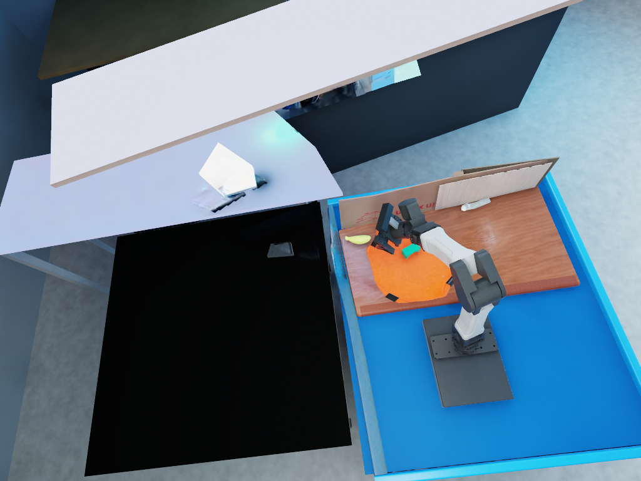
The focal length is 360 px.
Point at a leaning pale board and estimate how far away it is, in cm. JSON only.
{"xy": [496, 187], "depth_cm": 129.5}
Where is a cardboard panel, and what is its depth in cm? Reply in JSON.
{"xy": [360, 209], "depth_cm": 129.1}
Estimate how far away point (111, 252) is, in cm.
233.8
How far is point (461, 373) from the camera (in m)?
1.115
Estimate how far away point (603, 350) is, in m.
1.118
